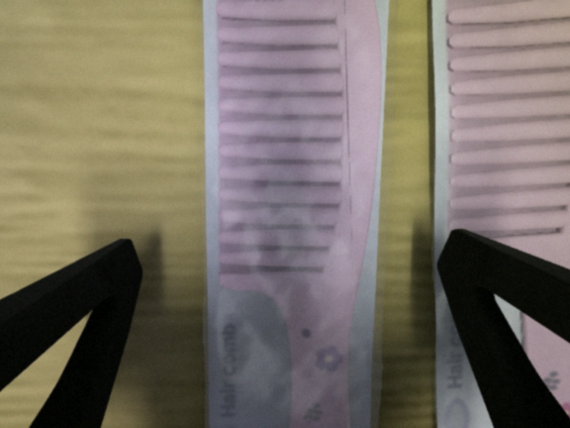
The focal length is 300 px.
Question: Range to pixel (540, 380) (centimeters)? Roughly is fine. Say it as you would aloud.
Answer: Seven centimetres.

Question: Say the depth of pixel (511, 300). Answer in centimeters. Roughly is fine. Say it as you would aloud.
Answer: Six centimetres.

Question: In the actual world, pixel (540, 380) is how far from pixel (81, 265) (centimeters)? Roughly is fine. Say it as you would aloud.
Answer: Ten centimetres.

